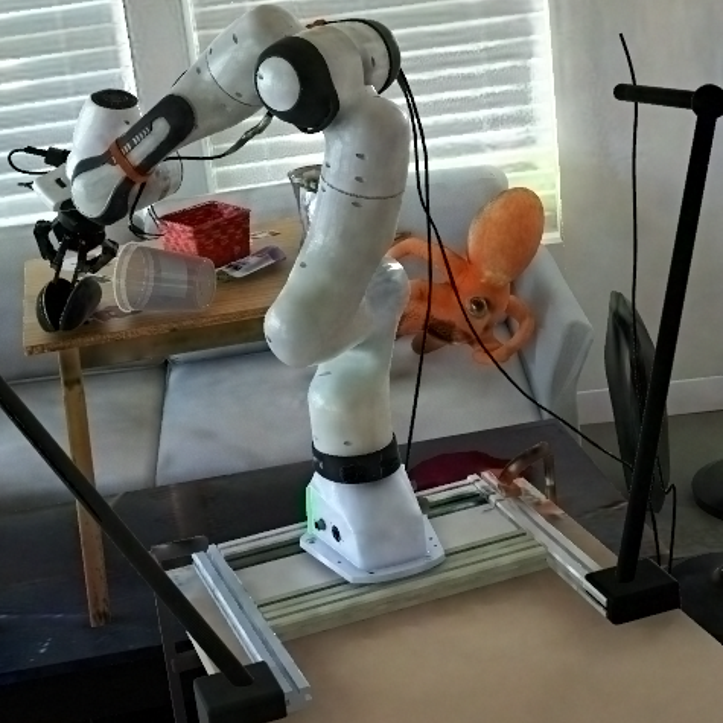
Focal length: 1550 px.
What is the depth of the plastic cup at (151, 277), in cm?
253.8
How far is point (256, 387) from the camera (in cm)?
366.4
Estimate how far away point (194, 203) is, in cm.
379.1
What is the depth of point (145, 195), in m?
2.20
